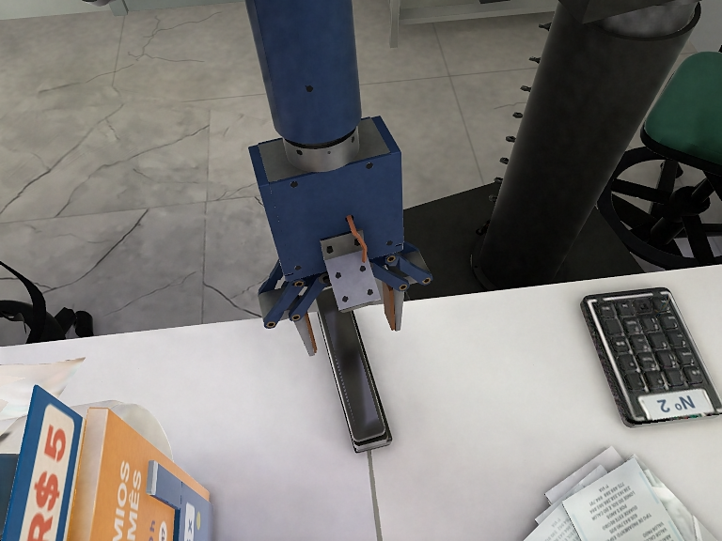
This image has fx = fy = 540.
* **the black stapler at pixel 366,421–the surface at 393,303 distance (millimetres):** 125
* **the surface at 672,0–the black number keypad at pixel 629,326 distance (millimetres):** 330
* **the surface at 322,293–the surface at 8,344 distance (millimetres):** 1349
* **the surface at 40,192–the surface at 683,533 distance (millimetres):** 1927
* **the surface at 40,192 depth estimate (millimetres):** 1774
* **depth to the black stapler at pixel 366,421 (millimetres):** 479
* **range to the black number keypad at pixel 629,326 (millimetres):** 550
